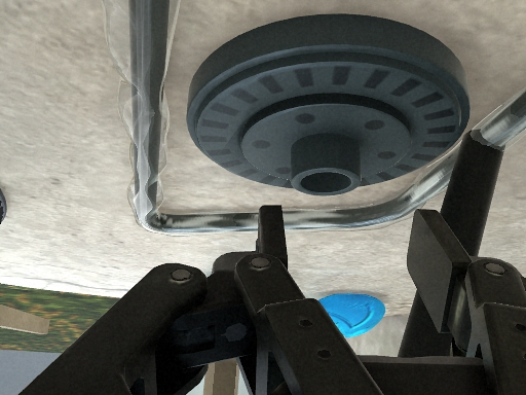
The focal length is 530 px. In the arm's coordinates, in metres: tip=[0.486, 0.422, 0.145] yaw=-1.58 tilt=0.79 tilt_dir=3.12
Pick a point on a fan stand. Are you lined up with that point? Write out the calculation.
Fan stand: at (143, 73)
Where the gripper would land, going straight down: (338, 87)
Gap right in the image ≈ -0.072 m
Gap up in the image ≈ 0.001 m
Image right, in the arm's axes = (cos(yaw), sin(yaw)) = (cos(-1.58), sin(-1.58)) = (-0.009, -1.000)
Image up, in the arm's axes = (-sin(yaw), cos(yaw)) = (1.000, -0.009)
Move = gap right × image right + gap up × image up = -0.072 × (-0.009, -1.000) + 0.001 × (1.000, -0.009) = (0.002, 0.072) m
New position = tip + move = (0.486, 0.422) + (0.002, 0.072) = (0.488, 0.494) m
Distance to move = √(0.002² + 0.072²) = 0.072 m
Lined up (within 0.02 m)? 0.072 ≥ 0.02, so no
